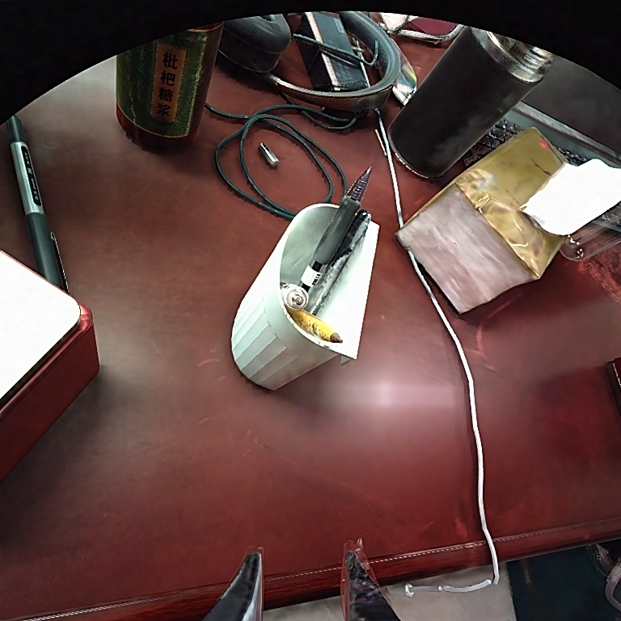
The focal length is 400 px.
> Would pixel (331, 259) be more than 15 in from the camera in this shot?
No
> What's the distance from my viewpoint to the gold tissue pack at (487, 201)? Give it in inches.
12.1 in
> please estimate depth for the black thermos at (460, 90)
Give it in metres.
0.348 m
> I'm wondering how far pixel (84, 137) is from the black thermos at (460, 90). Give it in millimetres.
309 mm
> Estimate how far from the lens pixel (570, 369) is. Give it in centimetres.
41.1 cm
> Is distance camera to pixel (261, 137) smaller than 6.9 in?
No
